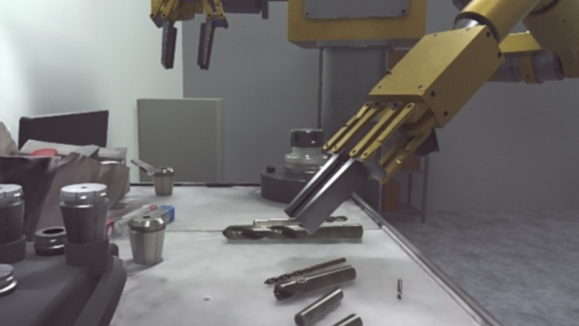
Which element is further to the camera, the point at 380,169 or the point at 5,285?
the point at 380,169

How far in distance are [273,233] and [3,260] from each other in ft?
0.744

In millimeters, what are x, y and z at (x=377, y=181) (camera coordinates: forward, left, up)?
(1049, -205, -44)

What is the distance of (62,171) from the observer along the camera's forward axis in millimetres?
372

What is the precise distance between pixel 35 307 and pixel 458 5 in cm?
97.3

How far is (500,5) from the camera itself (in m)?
0.427

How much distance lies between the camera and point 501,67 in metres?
0.728

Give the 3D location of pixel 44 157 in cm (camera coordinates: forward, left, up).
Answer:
(34.5, 19.0, 0.4)

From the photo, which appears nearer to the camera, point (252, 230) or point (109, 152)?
point (252, 230)

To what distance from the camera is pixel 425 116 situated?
400 millimetres

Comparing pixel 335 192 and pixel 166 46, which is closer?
pixel 335 192

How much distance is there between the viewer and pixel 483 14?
425mm

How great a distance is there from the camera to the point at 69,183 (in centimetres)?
38.9

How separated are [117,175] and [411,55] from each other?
347 millimetres

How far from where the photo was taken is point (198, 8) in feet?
3.606

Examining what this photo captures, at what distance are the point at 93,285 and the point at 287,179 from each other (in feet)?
1.082

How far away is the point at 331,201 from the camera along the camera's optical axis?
39.0cm
